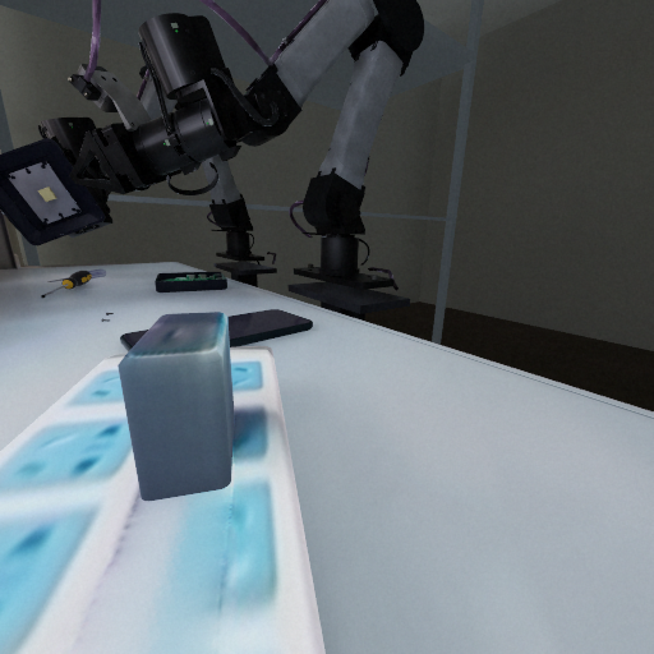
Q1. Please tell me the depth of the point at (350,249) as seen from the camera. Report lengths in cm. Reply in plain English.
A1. 51.4 centimetres.

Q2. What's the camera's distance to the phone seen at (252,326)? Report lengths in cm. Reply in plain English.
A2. The phone seen at (252,326) sits about 31.9 centimetres away.

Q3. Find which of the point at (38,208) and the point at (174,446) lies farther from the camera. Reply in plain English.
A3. The point at (38,208) is further.

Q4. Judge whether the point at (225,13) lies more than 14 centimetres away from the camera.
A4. yes

